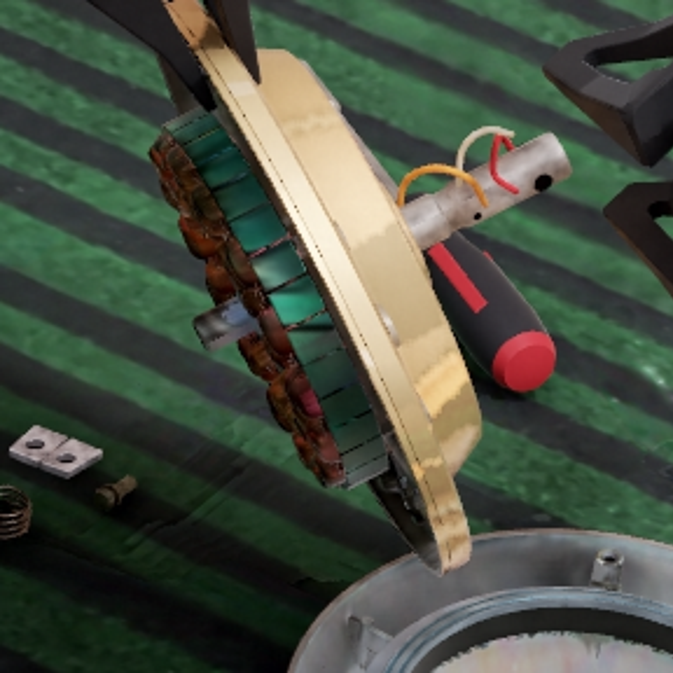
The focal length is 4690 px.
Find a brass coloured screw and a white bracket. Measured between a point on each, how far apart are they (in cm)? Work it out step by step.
Brass coloured screw: at (108, 498), depth ≈ 159.6 cm
White bracket: at (66, 470), depth ≈ 161.0 cm
Gap across the image ≈ 1.8 cm
Depth gap = 161.0 - 159.6 = 1.4 cm
Total distance = √(gap across the image² + depth gap²) = √(1.8² + 1.4²) = 2.3 cm
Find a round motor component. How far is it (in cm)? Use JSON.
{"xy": [340, 244], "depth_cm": 134.2}
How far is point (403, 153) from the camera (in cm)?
179.3
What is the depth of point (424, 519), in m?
1.476
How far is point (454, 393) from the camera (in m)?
1.394
